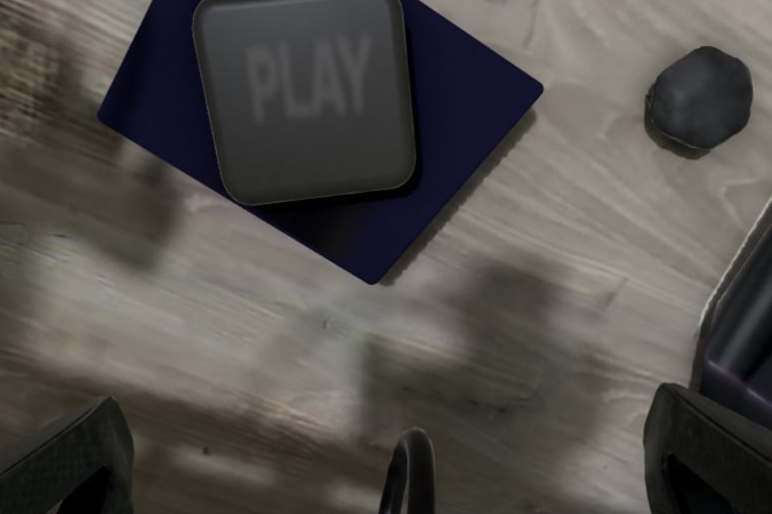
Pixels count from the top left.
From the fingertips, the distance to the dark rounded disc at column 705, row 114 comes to 11 inches.
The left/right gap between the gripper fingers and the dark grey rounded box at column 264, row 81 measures 2 inches to the left.
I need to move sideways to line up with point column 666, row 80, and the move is 6 inches to the right.
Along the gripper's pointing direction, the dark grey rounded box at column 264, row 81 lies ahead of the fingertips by 7 inches.
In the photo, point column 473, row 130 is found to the right of the gripper.
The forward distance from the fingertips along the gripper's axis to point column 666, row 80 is 9 inches.
